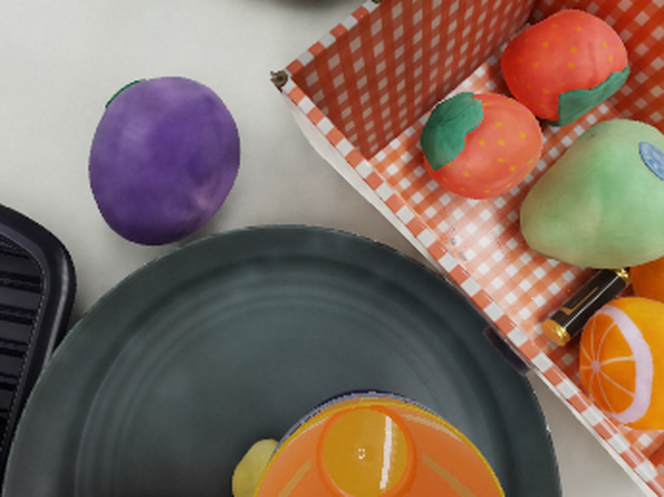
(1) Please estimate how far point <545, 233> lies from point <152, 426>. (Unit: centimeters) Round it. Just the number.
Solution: 22
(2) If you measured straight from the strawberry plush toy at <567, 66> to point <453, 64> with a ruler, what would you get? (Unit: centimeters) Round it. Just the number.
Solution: 5
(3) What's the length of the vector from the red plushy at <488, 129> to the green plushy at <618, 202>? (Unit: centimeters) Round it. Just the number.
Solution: 6
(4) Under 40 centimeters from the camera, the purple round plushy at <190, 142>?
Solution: yes
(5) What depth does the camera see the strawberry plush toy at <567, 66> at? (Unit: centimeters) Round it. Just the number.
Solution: 20
